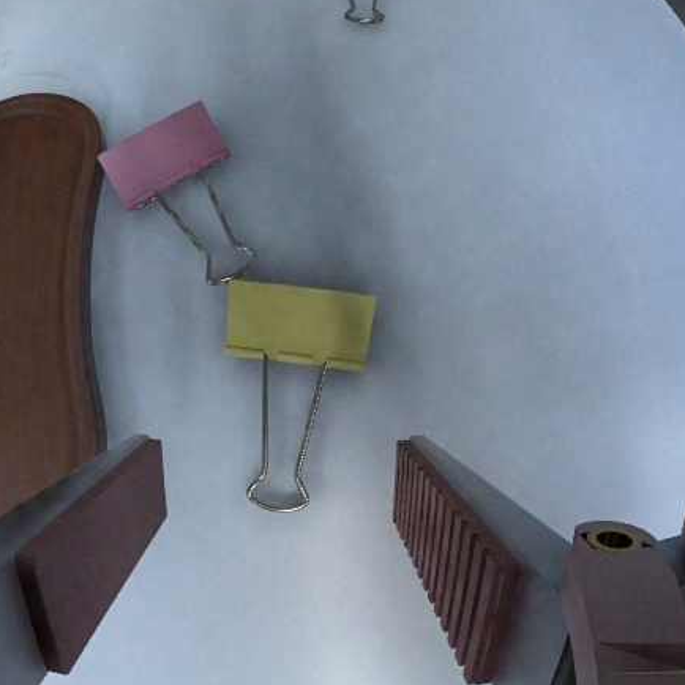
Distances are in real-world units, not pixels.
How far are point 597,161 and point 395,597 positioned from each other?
0.227m

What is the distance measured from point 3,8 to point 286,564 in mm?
411

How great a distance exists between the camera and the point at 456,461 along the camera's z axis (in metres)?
0.082

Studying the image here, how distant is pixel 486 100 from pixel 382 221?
0.098m

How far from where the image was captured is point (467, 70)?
21.5cm

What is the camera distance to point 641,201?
20.5cm

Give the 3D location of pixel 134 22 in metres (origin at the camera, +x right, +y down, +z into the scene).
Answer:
(-0.118, -0.193, 0.212)

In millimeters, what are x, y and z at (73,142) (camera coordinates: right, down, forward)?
(-126, -98, 182)

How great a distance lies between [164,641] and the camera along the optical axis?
140mm

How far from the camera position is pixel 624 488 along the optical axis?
0.168 m

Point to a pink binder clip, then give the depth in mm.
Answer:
(187, 136), 176 mm

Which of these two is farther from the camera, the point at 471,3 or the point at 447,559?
the point at 471,3

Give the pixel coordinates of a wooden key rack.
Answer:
[24, 258]

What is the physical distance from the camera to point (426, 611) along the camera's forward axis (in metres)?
0.151

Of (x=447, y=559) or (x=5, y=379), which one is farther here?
(x=5, y=379)

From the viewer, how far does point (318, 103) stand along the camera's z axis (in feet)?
0.659

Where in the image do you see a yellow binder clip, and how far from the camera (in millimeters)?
[330, 341], 163 millimeters

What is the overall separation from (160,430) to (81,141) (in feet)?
0.469

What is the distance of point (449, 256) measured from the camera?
0.186 m

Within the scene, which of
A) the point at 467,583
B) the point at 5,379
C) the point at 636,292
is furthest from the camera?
the point at 636,292
